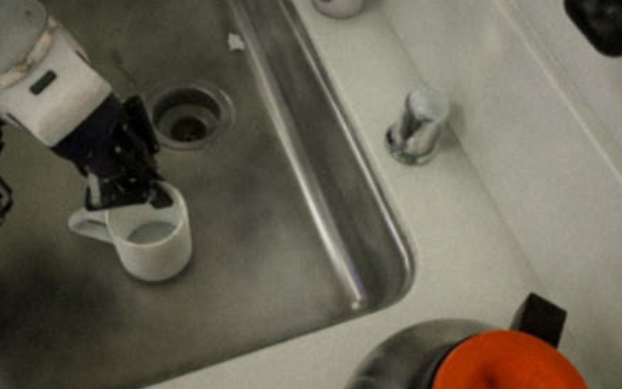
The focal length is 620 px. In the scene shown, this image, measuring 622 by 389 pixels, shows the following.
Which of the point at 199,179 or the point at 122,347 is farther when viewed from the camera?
the point at 199,179

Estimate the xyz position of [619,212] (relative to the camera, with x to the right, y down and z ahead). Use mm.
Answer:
(227, 13, 454)

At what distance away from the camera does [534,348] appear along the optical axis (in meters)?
0.338

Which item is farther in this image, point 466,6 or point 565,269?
point 466,6

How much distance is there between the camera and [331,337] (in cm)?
51.8

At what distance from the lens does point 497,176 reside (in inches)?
23.29

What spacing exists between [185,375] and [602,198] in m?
0.349

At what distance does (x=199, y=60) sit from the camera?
84.5 centimetres

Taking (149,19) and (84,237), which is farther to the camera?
(149,19)

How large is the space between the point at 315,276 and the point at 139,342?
20.0 cm

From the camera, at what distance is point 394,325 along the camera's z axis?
1.736ft

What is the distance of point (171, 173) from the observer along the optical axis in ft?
2.450

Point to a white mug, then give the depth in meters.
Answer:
(148, 237), 0.688 meters

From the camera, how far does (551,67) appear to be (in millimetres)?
495

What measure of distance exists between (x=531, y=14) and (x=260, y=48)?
41.5 cm

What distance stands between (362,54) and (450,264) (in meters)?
0.260

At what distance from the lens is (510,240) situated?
0.586m

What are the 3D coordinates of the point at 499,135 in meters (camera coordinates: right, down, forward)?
(0.174, -0.054, 0.573)
